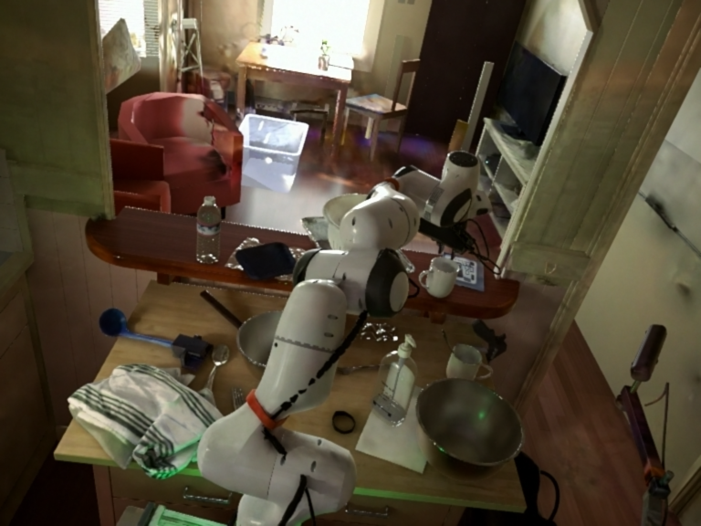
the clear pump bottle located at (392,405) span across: 10 cm
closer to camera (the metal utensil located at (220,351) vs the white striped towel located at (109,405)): The white striped towel
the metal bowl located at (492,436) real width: 25 cm
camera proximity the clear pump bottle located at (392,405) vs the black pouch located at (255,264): The clear pump bottle
